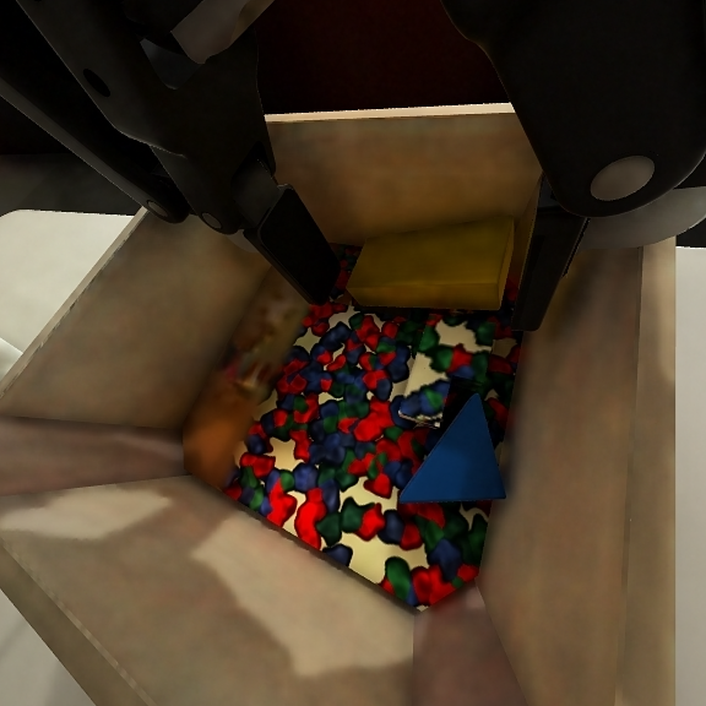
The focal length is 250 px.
The 3D distance between the blue triangle seen at (x=440, y=481) and the yellow block seen at (x=438, y=276) comes to 6.5 cm.
The picture puts the yellow block seen at (x=438, y=276) at a depth of 8.4 cm.
Measured from the camera, the farther of the surface at (x=148, y=634) and the blue triangle seen at (x=440, y=481) is the blue triangle seen at (x=440, y=481).
Comparing the surface at (x=75, y=493) with the surface at (x=650, y=548), the nearer to the camera is the surface at (x=650, y=548).
The camera is separated from the surface at (x=387, y=468) by 8.4 cm.
From the look of it, the surface at (x=186, y=235) is 9.1 cm from the camera.
